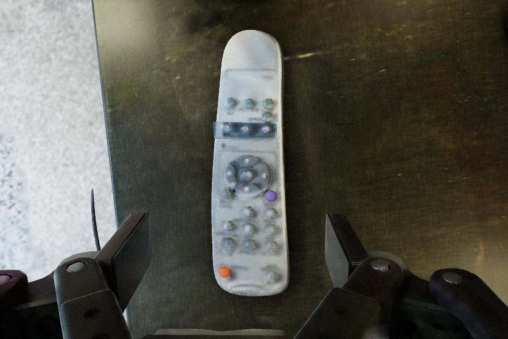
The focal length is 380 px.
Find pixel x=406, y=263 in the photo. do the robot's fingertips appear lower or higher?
In the photo, the robot's fingertips appear higher than pixel x=406, y=263.

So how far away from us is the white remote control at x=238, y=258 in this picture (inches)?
I'd estimate 9.4 inches.

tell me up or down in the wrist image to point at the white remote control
Head down to aim at the white remote control.

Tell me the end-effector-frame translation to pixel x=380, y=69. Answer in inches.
Go 3.4 inches right, 2.4 inches up and 4.0 inches forward.

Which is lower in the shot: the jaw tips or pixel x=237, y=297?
Pixel x=237, y=297 is lower in the shot.

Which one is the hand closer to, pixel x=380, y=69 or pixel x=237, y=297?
closer: pixel x=237, y=297

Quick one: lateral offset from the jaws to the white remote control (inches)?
Looks like 0.2 inches left.

